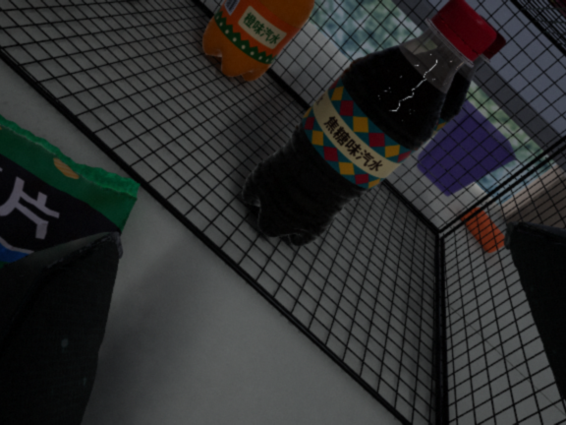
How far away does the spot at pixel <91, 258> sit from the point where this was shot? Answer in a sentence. The picture puts the spot at pixel <91, 258> at a depth of 8.8 cm.
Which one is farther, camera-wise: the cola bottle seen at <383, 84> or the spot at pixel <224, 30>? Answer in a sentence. In this photo, of the cola bottle seen at <383, 84> and the spot at pixel <224, 30>, the more distant one is the spot at pixel <224, 30>.
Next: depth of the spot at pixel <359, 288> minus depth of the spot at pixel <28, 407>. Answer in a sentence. The depth of the spot at pixel <359, 288> exceeds that of the spot at pixel <28, 407> by 27.1 cm.
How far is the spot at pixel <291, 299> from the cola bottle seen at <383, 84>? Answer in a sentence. The spot at pixel <291, 299> and the cola bottle seen at <383, 84> are 12.3 cm apart.
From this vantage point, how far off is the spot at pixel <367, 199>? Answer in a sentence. In this image, the depth of the spot at pixel <367, 199> is roughly 44.7 cm.
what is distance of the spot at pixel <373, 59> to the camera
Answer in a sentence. The camera sees the spot at pixel <373, 59> at a depth of 25.2 cm.
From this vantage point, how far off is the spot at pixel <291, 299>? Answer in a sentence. The picture puts the spot at pixel <291, 299> at a depth of 28.0 cm.
